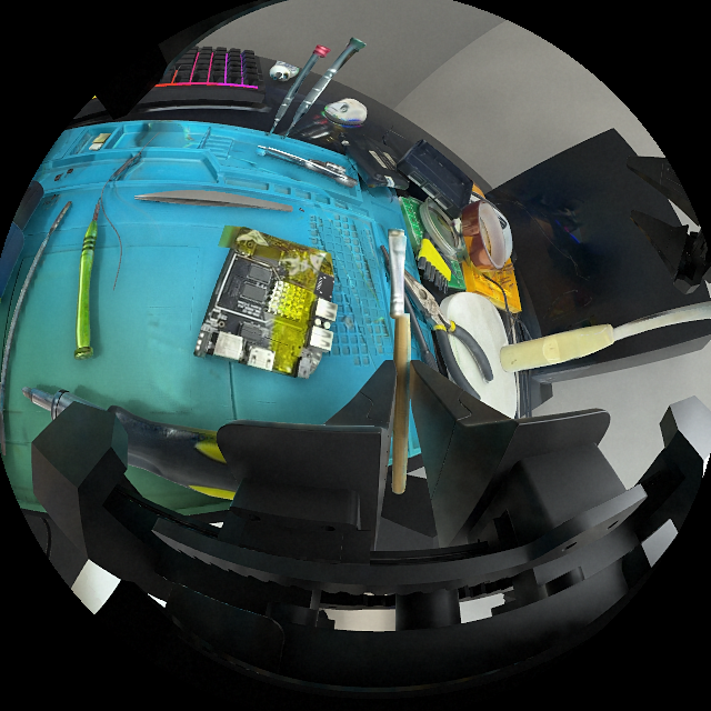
| the circuit board located at column 287, row 290 camera distance | 0.152 meters |
| depth to pixel column 214, row 396 | 0.125 meters |
| the needle nose pliers located at column 438, row 317 camera range | 0.218 meters |
| pixel column 214, row 472 z-depth | 0.091 meters |
| the brush located at column 397, row 483 depth | 0.110 meters |
| pixel column 96, row 310 camera depth | 0.089 meters |
| nearer the camera, pixel column 320, row 362 or pixel column 592, row 214 | pixel column 320, row 362 |
